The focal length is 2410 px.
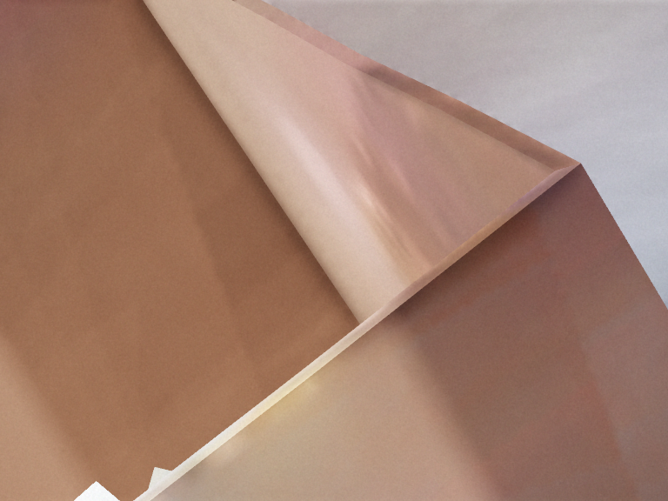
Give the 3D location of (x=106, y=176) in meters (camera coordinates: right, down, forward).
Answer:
(-0.110, -0.036, 1.160)

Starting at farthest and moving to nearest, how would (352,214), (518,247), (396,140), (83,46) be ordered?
(83,46), (352,214), (396,140), (518,247)

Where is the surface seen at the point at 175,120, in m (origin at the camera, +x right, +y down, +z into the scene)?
(-0.077, -0.063, 1.165)

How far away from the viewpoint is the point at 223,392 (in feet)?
3.98

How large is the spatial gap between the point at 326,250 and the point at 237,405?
107mm

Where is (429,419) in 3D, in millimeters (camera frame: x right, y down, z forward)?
(27, 48, 688)

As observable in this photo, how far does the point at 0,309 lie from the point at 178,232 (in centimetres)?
9.5

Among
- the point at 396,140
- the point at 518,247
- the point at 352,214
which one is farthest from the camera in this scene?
the point at 352,214

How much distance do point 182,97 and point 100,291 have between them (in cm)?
10.3

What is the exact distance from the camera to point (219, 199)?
3.887 feet

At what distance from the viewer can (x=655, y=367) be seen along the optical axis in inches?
27.97

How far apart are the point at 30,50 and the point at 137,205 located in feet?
0.31

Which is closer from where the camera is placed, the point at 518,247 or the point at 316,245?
the point at 518,247

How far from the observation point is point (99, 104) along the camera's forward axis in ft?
3.77

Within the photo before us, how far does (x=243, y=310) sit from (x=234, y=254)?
3.0 cm

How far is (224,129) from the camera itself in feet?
3.86

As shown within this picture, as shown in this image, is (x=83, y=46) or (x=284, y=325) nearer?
(x=83, y=46)

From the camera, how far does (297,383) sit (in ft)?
2.20

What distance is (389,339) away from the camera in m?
0.68

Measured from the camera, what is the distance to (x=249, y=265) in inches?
47.24

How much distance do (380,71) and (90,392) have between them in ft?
1.38

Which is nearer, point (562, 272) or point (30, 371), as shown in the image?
point (562, 272)

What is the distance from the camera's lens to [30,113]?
1138 mm
